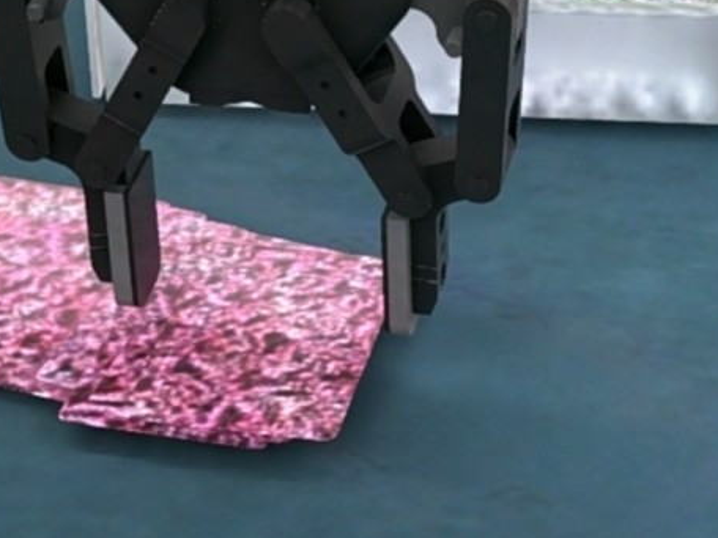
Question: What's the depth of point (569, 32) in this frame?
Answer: 105.4 centimetres

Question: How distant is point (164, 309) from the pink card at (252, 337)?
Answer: 3.0 centimetres

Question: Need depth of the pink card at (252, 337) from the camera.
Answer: 96.0 centimetres

